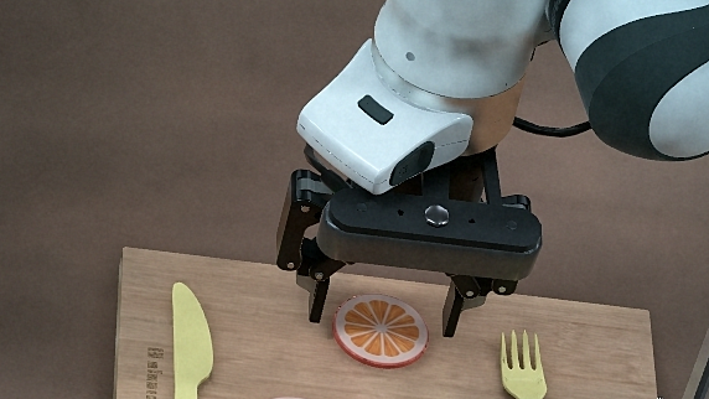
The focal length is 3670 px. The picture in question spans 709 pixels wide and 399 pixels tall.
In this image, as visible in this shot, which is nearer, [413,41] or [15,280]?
[413,41]

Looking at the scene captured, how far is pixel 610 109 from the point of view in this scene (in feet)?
6.356

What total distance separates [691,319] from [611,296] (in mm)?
51

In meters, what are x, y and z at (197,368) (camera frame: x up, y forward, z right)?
(-0.099, 2.147, -0.092)

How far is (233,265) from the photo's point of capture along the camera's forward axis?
221.7 centimetres

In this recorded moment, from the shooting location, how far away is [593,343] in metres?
2.227

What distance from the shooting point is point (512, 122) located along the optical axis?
2.051 m

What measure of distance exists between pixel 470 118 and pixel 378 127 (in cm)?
5.1

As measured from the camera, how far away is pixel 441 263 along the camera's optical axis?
6.635 feet

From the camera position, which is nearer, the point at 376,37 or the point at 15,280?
the point at 376,37

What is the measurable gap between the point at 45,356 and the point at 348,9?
0.390 meters

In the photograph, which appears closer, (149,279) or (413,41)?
(413,41)

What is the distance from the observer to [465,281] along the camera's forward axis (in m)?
2.145

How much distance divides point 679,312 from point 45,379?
0.409 meters

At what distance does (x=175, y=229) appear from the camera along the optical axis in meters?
2.255

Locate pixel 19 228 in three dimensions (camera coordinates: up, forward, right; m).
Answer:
(-0.018, 2.231, -0.204)

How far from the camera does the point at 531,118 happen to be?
7.832ft

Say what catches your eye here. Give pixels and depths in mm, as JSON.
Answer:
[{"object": "orange slice", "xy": [376, 321], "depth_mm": 2199}]
